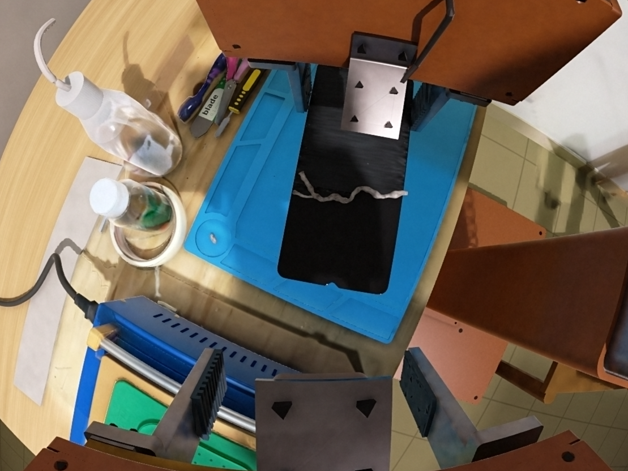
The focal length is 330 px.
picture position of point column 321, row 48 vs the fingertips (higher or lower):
higher
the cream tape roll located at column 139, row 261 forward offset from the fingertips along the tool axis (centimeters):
19.7
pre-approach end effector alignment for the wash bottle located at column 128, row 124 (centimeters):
16.6 left; 14.6 up
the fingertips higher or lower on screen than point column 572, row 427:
higher
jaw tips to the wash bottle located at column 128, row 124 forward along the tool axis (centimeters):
13.3
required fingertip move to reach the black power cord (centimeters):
30.8 left; 0.3 up; 17.3 forward
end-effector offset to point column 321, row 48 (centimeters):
0.4 right; 15.3 up; 0.6 forward
